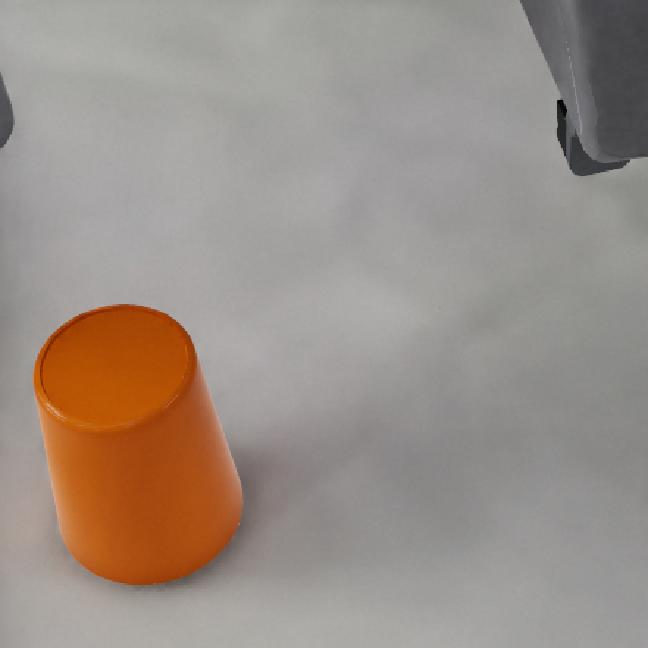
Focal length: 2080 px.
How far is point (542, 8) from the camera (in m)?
0.532
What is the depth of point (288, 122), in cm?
83.2
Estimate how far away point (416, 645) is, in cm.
67.2
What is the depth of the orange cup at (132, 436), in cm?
70.6
